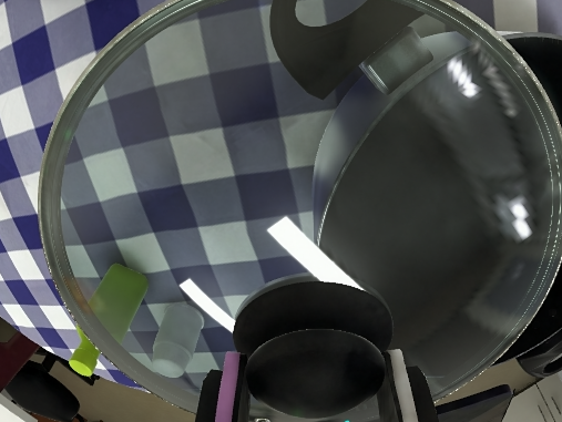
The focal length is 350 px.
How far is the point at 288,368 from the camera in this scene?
0.314 feet

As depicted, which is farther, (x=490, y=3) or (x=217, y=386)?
(x=490, y=3)

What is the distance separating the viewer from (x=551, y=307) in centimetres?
22.8

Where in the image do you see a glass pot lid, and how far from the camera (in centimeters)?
[430, 168], 9.6 centimeters

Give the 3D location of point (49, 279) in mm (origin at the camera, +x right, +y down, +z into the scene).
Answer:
(-269, 84, 343)

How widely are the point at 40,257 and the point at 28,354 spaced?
700 mm

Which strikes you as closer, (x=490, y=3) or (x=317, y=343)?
(x=317, y=343)

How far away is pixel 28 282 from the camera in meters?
0.350

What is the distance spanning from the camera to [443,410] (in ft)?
1.254

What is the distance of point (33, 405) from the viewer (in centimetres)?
118.7

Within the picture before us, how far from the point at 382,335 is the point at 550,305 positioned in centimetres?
22.5

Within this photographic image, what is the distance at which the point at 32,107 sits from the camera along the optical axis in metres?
0.247

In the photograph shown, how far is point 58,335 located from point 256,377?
17.03 inches

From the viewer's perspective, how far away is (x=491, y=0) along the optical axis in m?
0.193

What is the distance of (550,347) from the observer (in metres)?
0.224

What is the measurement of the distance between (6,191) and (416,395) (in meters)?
0.390

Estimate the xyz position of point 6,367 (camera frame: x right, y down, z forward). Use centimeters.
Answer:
(-72.7, 42.7, 66.8)
